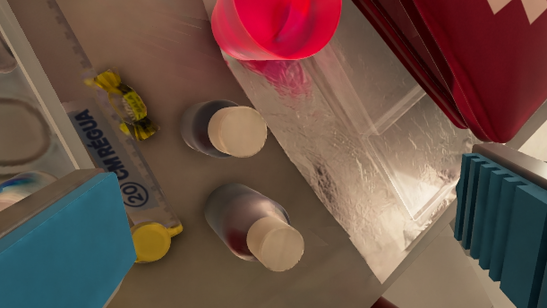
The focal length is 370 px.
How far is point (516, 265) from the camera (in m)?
0.063
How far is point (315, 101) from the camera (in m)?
0.313
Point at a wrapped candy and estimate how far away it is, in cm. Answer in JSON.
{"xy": [125, 106], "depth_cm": 24.3}
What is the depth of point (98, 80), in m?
0.238
